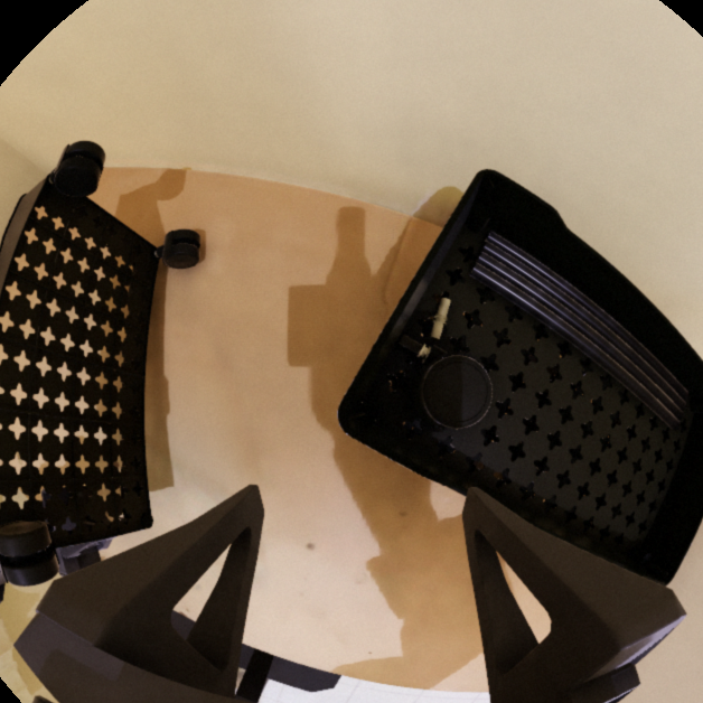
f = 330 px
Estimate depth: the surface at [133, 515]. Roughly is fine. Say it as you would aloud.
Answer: twenty-four centimetres
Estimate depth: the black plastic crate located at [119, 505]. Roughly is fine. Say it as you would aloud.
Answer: twenty-three centimetres
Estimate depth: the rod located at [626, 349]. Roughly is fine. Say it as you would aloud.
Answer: twenty centimetres
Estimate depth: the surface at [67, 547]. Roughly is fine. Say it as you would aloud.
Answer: twenty centimetres
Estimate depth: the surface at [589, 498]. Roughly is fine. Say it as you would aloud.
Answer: twenty centimetres
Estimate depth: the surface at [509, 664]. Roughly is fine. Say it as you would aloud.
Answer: five centimetres
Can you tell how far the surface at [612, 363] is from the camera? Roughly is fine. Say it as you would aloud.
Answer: twenty centimetres
